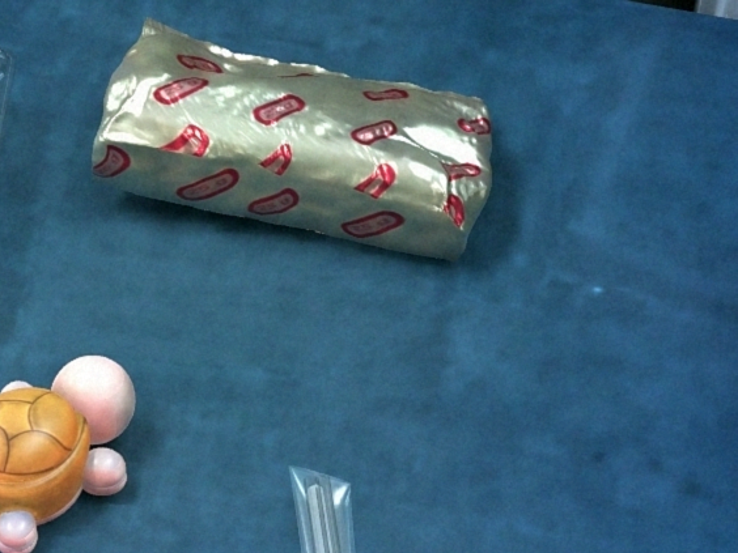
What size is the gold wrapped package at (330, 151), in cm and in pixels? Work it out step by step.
True size ~ 14.9 cm
Edges: (104, 96), (490, 190)
Size in the image = sqrt((490 - 104)**2 + (190 - 96)**2) = 397 px
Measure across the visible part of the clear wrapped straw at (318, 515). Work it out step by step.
True size ~ 1.8 cm
Edges: (297, 517), (351, 512)
Size in the image = sqrt((351 - 297)**2 + (517 - 512)**2) = 54 px
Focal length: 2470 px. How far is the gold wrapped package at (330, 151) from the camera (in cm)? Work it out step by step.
Depth = focal length * true size / size in the image = 2470 * 14.9 / 397 = 92.7 cm
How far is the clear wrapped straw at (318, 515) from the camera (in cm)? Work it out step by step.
Depth = focal length * true size / size in the image = 2470 * 1.8 / 54 = 82.3 cm
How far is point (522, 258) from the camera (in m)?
0.939
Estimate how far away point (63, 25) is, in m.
1.037
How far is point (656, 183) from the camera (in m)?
0.975
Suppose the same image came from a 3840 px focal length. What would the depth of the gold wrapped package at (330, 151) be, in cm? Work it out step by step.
Depth = focal length * true size / size in the image = 3840 * 14.9 / 397 = 144.1 cm
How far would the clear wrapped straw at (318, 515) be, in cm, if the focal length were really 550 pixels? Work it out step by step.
Depth = focal length * true size / size in the image = 550 * 1.8 / 54 = 18.3 cm
